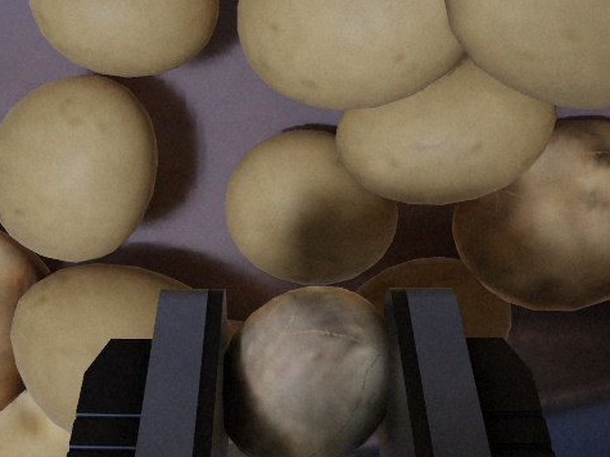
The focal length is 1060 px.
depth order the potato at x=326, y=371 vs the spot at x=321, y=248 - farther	The spot at x=321, y=248.
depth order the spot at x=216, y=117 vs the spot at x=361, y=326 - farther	The spot at x=216, y=117.
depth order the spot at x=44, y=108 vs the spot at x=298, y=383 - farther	The spot at x=44, y=108.
